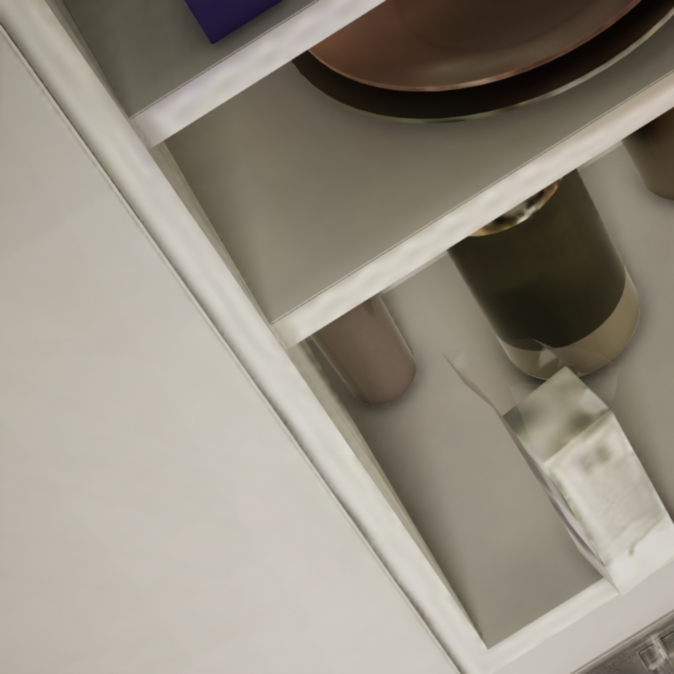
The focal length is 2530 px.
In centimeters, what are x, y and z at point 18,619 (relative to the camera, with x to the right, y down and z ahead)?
(-13.5, 11.9, 107.2)

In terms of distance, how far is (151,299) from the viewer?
3.237ft

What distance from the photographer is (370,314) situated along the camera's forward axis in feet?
4.319

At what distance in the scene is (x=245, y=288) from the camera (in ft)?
3.518

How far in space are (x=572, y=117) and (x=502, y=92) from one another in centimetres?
3.1

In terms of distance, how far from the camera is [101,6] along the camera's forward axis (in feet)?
3.361

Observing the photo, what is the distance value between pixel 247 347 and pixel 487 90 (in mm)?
152

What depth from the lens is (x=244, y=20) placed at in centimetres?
97.8

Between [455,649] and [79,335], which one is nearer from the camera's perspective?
[79,335]

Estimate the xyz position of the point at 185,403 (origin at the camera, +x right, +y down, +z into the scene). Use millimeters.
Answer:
(-62, 27, 1029)

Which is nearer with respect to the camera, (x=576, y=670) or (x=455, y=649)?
(x=455, y=649)

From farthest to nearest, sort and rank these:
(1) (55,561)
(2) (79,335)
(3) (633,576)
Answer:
(3) (633,576), (1) (55,561), (2) (79,335)

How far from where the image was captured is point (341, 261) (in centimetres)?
107.5

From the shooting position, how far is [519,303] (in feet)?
4.177

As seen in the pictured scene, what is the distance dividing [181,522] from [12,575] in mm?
75

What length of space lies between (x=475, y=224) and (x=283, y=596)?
191 mm

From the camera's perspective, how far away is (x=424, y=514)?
1308 millimetres
